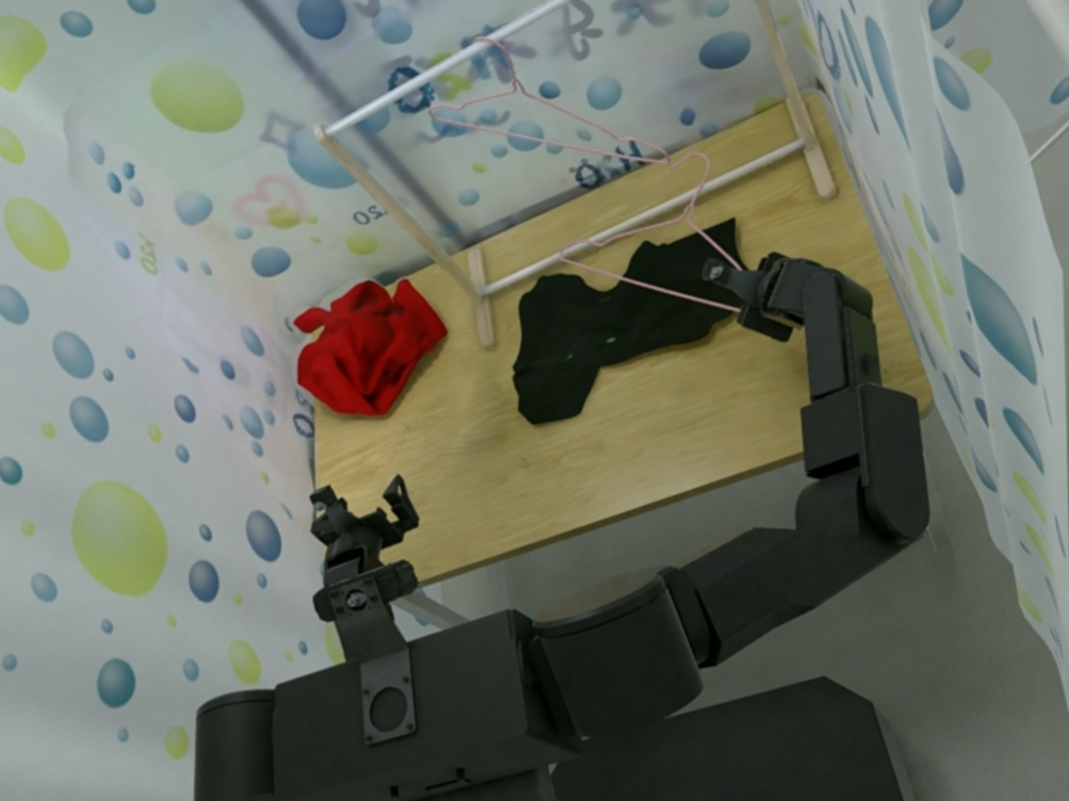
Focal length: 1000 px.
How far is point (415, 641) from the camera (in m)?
0.899
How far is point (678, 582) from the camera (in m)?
0.865
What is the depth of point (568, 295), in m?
1.607
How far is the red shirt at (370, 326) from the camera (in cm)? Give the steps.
Actual size ≈ 26.5 cm
Opposite edges: (316, 398), (407, 279)
Apparent size = √((407 - 316)² + (398 - 279)²) = 150 px
Depth = focal length · actual size / apparent size = 1000 · 26.5 / 150 = 176.7 cm
